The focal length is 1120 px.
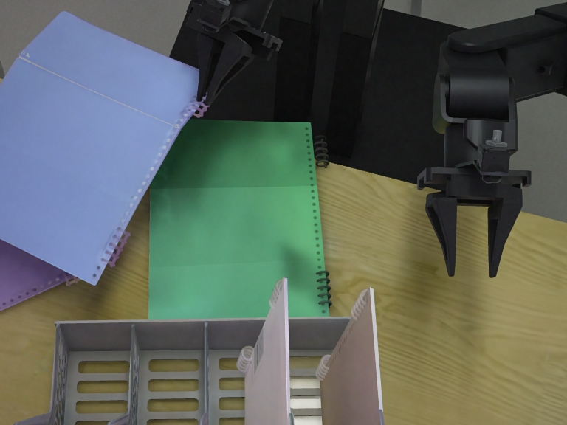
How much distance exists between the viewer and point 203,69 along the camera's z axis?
125.9 cm

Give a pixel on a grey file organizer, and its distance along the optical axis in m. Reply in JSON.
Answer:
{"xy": [97, 341], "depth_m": 1.261}

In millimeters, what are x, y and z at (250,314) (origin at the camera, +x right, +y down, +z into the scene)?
(-38, 120, 1311)

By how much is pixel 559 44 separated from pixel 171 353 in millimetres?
551

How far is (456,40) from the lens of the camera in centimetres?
113.7

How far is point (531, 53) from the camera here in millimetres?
1174

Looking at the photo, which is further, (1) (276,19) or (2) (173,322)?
(1) (276,19)

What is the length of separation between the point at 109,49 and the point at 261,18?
0.637 feet

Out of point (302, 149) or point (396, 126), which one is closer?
point (302, 149)

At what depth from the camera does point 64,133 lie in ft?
4.12

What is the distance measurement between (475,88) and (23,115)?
511 mm

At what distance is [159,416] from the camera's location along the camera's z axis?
1.25m

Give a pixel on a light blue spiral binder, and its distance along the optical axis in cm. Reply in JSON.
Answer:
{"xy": [55, 196], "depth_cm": 123.4}

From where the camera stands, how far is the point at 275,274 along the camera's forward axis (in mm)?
1333

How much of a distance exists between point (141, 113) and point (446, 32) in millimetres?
1005

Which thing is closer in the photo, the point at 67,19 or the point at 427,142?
the point at 67,19

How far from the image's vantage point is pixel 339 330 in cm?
125.0

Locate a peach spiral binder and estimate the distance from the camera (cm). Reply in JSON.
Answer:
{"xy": [355, 374], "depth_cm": 109.3}

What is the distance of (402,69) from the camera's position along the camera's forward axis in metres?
2.08

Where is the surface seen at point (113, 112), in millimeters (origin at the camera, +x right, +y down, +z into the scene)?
(-192, -113, 1264)

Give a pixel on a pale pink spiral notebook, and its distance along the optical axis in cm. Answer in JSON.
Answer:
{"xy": [270, 370], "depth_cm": 109.7}
